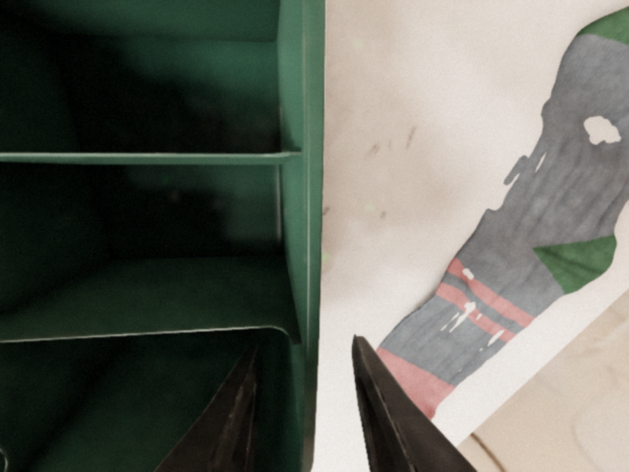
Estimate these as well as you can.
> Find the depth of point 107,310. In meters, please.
About 0.088 meters.
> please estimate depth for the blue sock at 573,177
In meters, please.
About 0.143 meters.
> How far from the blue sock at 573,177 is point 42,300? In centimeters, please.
About 29.1 centimeters.
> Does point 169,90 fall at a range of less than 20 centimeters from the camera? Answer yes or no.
Yes.
